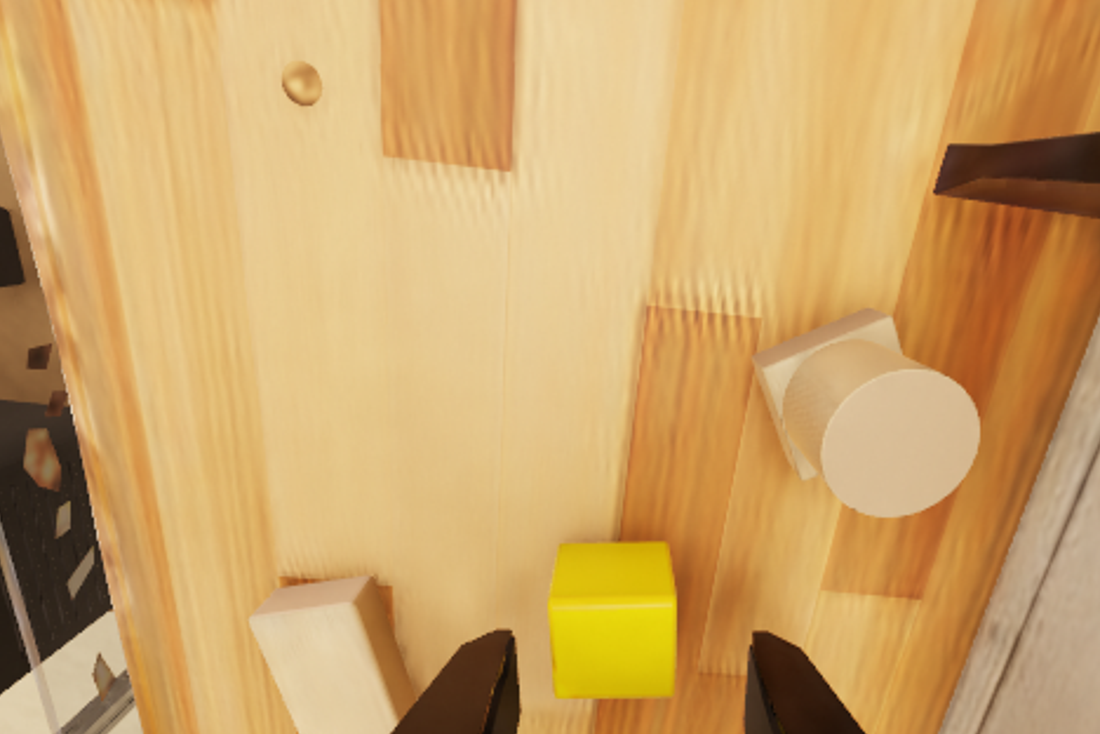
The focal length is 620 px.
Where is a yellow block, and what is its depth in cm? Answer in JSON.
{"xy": [626, 636], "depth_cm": 14.6}
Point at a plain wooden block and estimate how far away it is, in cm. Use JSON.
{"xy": [334, 681], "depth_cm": 16.7}
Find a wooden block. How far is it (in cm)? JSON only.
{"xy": [783, 358], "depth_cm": 13.8}
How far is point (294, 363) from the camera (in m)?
0.152
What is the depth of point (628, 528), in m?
0.169
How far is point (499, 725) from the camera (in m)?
0.115
